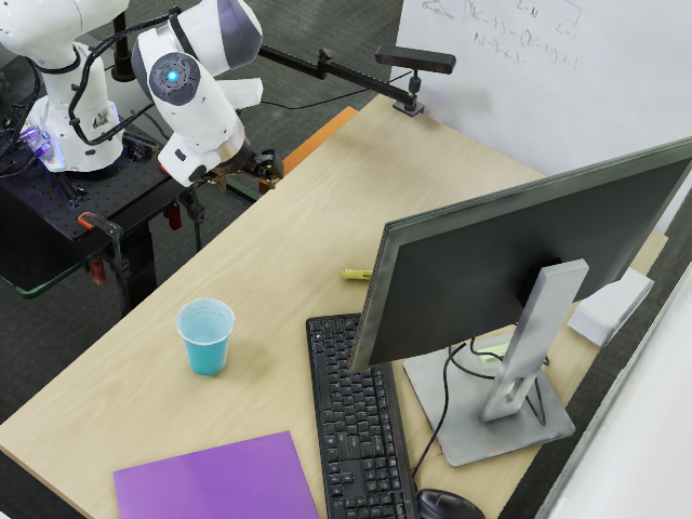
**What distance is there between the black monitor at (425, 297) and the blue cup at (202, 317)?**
The blue cup at (202, 317) lies at a distance from the black monitor at (425, 297) of about 0.46 meters.

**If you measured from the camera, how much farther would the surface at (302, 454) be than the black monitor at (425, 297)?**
The surface at (302, 454) sits deeper in the scene than the black monitor at (425, 297), by 0.22 meters.

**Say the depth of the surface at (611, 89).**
The surface at (611, 89) has a depth from the camera of 1.72 meters.

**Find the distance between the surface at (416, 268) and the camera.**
The range from the camera to the surface at (416, 268) is 1.11 meters.

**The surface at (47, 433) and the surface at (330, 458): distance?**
Between the surface at (47, 433) and the surface at (330, 458), the distance is 0.46 meters.

